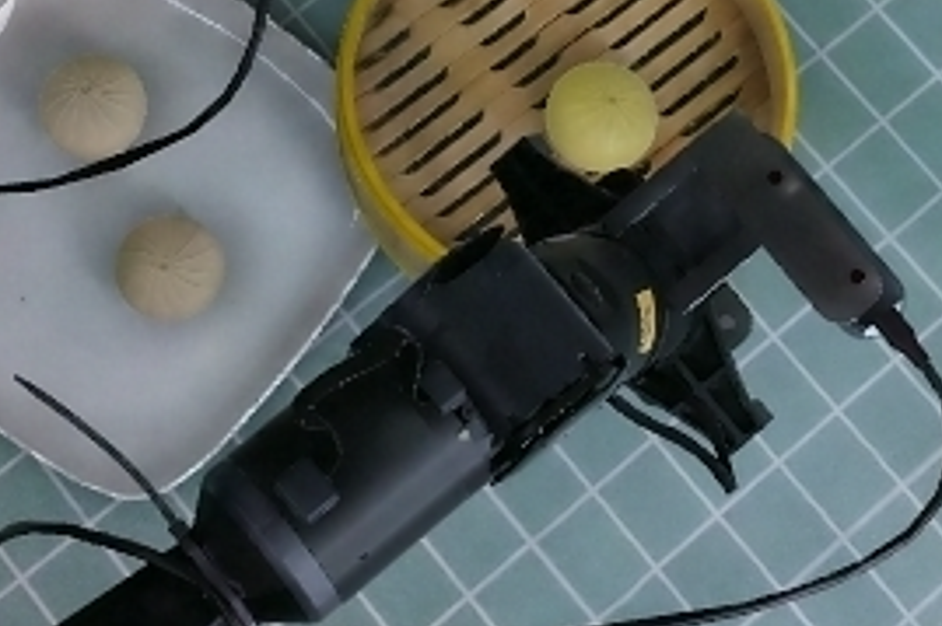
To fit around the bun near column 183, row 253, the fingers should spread 2.0 inches.
